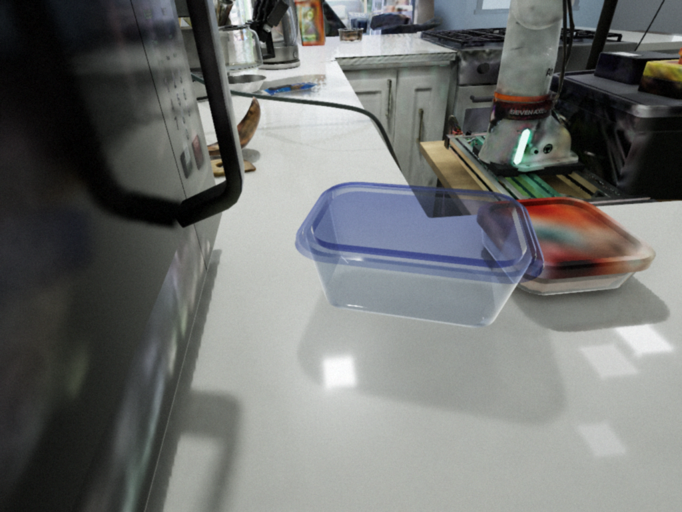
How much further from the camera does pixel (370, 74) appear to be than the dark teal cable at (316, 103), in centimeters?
86.6 centimeters
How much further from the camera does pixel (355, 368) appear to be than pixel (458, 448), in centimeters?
4.5 centimeters
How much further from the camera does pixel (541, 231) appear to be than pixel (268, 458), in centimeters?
11.7 centimeters
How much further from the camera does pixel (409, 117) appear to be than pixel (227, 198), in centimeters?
147.0 centimeters
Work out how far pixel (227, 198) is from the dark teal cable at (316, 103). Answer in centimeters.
54.6 centimeters
